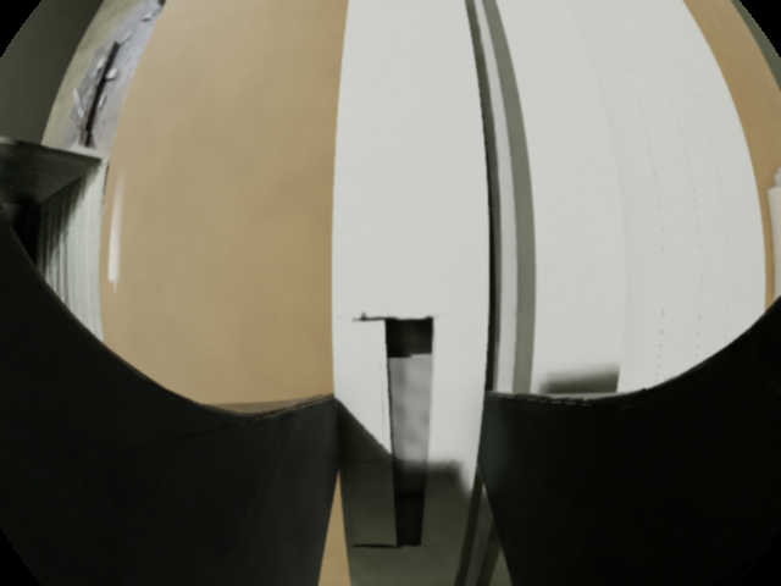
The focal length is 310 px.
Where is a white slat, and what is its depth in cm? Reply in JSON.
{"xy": [397, 65], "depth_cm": 7.9}
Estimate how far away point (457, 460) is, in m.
0.083
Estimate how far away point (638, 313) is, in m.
0.132
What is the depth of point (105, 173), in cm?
99.7
